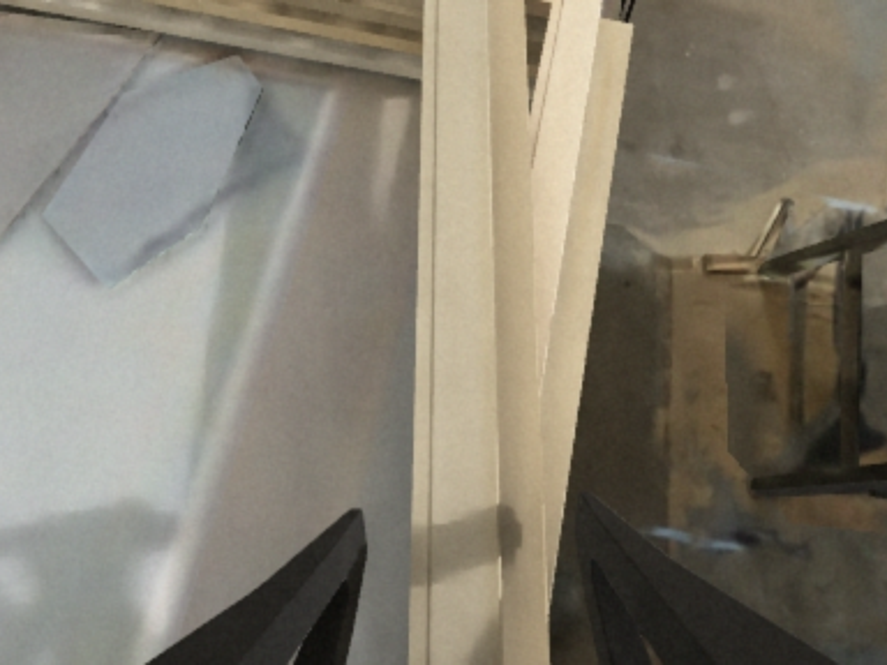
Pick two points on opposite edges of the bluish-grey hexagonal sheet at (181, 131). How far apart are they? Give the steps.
Actual size ≈ 13.8 cm
Opposite edges: (90, 268), (233, 55)
Size in pixels = √((233 - 90)² + (268 - 55)²) = 257 px
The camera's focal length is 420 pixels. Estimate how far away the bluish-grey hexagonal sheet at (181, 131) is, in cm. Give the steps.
Distance = focal length × actual size / size in pixels = 420 × 13.8 / 257 = 22.6 cm
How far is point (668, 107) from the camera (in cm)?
126.4
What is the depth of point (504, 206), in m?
0.14
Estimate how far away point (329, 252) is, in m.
0.21
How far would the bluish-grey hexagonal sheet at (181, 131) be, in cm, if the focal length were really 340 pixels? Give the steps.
Distance = focal length × actual size / size in pixels = 340 × 13.8 / 257 = 18.3 cm
